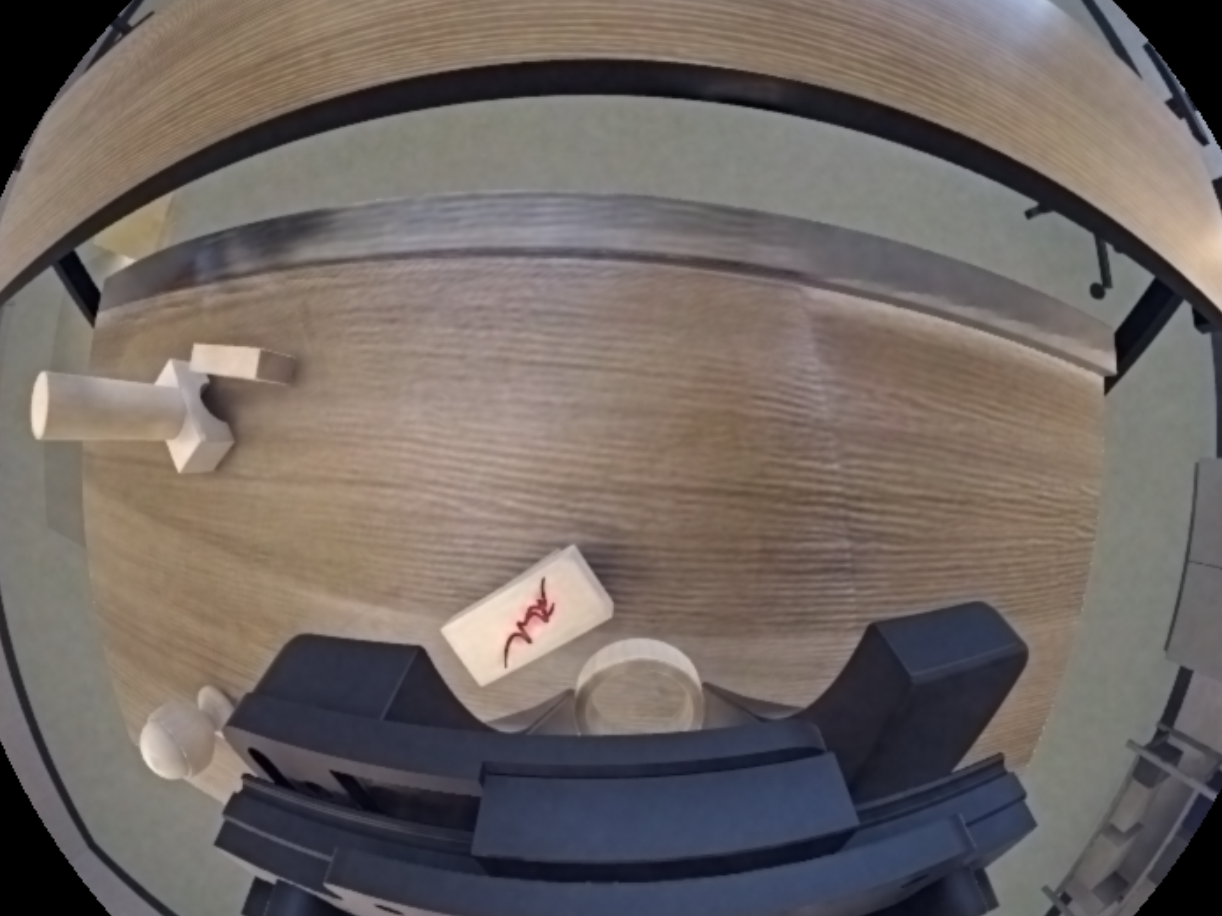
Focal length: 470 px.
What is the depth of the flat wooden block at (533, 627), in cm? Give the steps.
True size ≈ 2.9 cm
Edges: (507, 583), (548, 652)
Size in pixels = √((548 − 507)² + (652 − 583)²) = 80 px
Depth = focal length × true size / size in pixels = 470 × 2.9 / 80 = 17.0 cm
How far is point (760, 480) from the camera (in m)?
0.205
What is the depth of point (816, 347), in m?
0.202
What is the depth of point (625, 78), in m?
0.077
